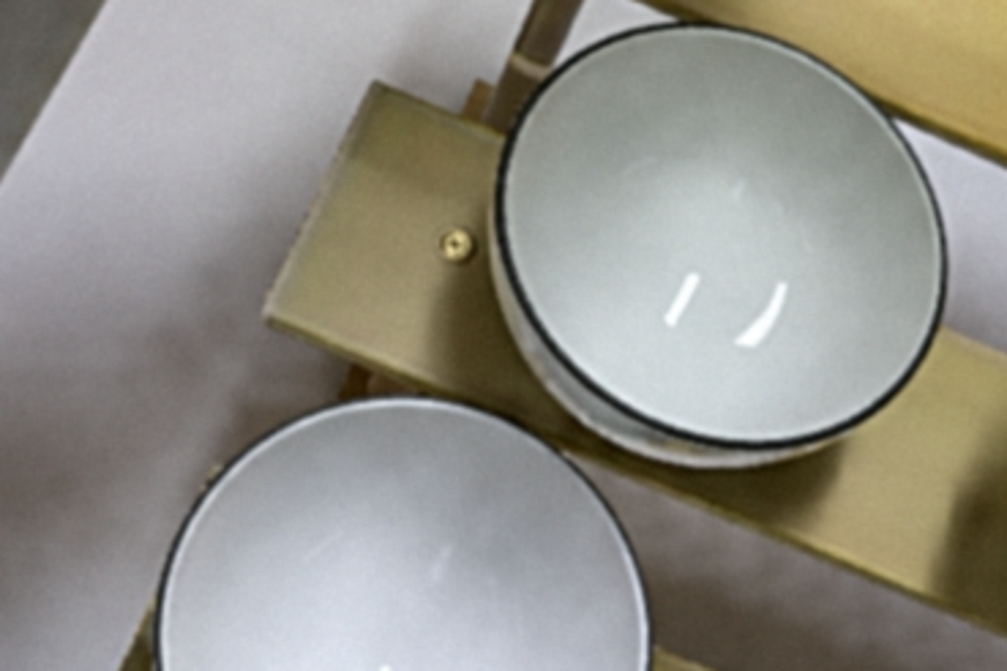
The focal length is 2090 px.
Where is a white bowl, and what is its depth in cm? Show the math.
Pixel: (432, 634)
Edge pixels: (153, 643), (651, 643)
Apparent span = 651 - 153 = 498 px
True span: about 11.5 cm
Distance from the camera = focal length * true span / apparent span = 2090 * 11.5 / 498 = 48.3 cm
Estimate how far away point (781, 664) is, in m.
0.657
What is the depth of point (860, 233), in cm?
54.4
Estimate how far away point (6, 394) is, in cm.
62.0
